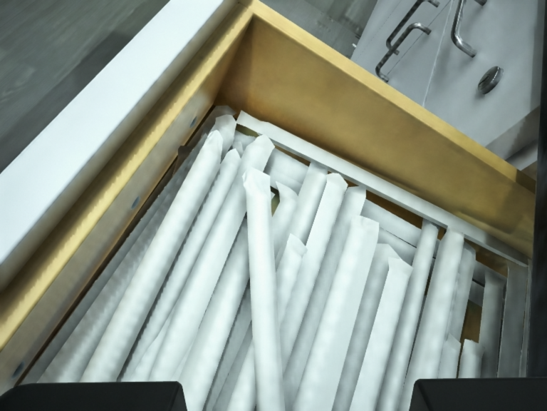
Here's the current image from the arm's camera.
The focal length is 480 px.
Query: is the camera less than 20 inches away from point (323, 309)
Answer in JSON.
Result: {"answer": true}
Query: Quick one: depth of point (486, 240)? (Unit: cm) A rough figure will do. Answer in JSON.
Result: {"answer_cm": 33}
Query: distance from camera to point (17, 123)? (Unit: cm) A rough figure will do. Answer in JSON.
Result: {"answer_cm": 104}
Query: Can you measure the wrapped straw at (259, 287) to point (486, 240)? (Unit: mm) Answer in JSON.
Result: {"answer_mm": 184}
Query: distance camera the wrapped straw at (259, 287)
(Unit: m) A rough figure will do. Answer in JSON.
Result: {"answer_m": 0.23}
